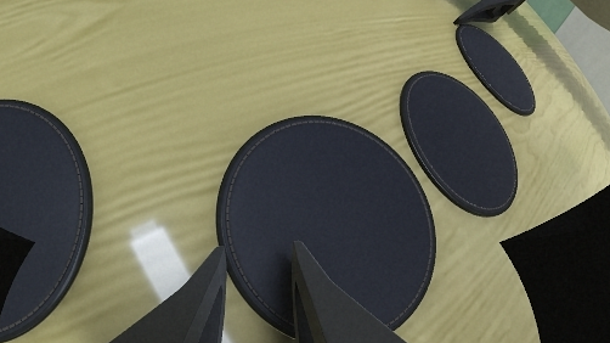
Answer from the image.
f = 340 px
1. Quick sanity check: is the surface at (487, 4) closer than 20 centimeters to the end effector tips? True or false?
false
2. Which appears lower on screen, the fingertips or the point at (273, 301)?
the point at (273, 301)
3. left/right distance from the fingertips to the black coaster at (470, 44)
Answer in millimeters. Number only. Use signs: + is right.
197
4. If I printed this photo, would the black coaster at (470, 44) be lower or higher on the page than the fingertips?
higher
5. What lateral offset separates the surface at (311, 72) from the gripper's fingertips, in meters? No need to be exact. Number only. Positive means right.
0.03
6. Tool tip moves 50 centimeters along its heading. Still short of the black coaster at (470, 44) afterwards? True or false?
false
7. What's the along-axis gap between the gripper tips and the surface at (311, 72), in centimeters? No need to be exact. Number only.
10
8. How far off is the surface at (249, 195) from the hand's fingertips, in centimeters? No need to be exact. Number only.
3
